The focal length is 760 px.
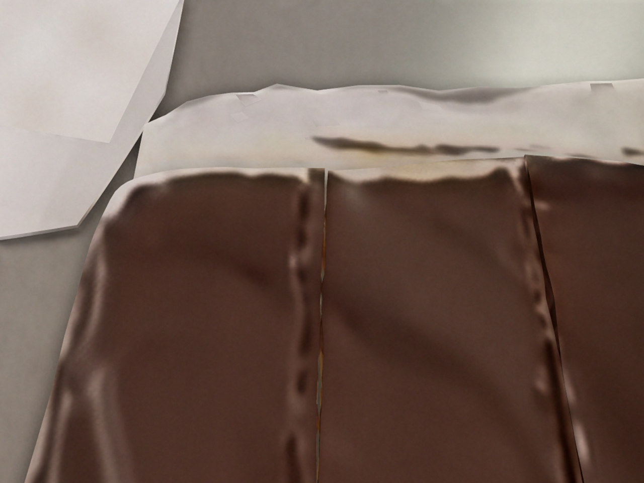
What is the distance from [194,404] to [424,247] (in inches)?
2.64

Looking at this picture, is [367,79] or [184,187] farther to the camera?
[367,79]

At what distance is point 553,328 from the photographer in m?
0.177

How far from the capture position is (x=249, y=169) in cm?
20.2

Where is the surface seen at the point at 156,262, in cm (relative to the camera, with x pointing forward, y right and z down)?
(18.3, -4.0, 0.5)

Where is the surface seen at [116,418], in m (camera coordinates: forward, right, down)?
(0.159, -0.043, 0.037)

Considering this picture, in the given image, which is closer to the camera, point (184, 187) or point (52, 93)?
point (184, 187)

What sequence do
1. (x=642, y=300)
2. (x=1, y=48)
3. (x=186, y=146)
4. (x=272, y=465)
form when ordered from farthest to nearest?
(x=1, y=48) > (x=186, y=146) > (x=642, y=300) > (x=272, y=465)

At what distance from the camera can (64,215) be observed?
8.66 inches

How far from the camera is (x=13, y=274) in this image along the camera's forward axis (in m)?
0.211

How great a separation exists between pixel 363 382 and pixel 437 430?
0.019 metres

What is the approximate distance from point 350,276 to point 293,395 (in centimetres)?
3.4

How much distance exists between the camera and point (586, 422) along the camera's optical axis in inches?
6.31

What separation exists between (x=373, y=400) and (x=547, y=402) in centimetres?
3.7

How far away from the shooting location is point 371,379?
0.166m

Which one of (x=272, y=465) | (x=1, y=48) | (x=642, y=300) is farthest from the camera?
(x=1, y=48)

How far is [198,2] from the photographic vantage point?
285 mm

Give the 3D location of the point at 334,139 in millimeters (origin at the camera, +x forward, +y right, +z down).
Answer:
(240, 4, -32)

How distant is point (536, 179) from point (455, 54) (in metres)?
0.087

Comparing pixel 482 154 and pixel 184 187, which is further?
pixel 482 154

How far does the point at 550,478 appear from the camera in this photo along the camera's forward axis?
0.502 ft

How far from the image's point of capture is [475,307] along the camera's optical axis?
17.7 cm

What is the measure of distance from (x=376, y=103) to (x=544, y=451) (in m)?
0.128
